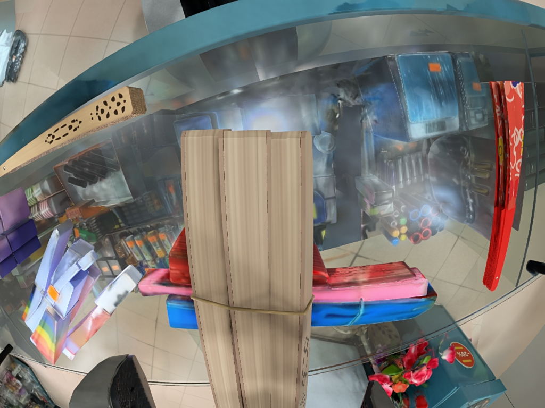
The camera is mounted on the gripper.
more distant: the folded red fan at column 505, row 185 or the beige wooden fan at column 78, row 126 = the folded red fan
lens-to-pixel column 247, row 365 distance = 13 centimeters
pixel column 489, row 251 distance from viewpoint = 21 centimeters
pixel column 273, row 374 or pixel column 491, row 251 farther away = pixel column 491, row 251
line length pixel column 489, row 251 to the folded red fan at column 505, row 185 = 8 centimeters
